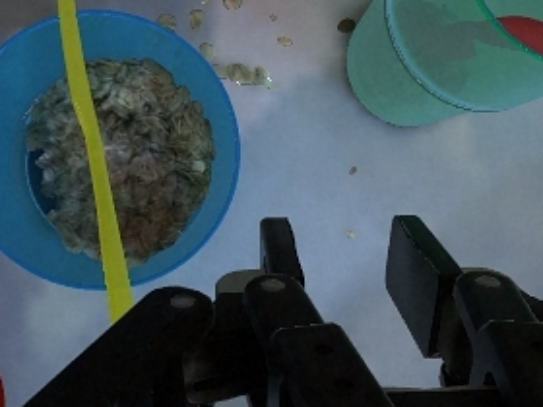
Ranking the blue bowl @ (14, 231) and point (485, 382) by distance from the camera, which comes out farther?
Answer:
The blue bowl @ (14, 231) is the more distant one.
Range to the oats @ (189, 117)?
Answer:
Roughly 30.1 centimetres.
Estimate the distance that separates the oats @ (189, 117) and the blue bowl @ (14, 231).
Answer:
roughly 9.6 centimetres
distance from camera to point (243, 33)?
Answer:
Around 33.0 centimetres.
